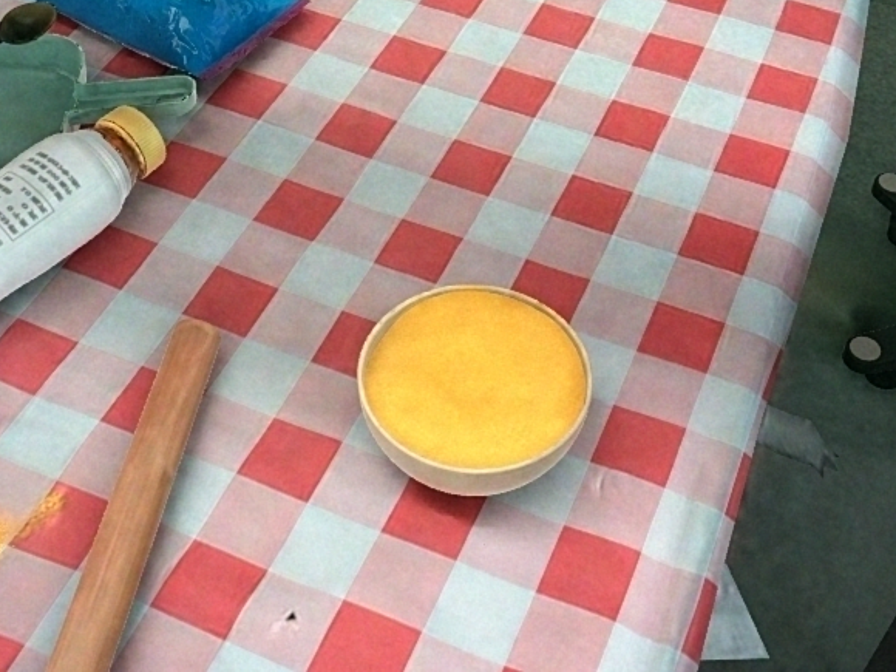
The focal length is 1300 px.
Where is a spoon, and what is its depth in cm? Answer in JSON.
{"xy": [14, 28], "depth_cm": 78.6}
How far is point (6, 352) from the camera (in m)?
0.701
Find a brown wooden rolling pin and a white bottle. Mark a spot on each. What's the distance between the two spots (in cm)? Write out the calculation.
Brown wooden rolling pin: pixel (192, 342), depth ≈ 67.8 cm
White bottle: pixel (78, 172), depth ≈ 72.0 cm
Offset in the image plane ≈ 11.6 cm
Depth offset = 72.0 − 67.8 = 4.2 cm
Distance = √(offset in the image plane² + depth offset²) = √(11.6² + 4.2²) = 12.3 cm
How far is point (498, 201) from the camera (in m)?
0.800
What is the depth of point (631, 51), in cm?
90.8
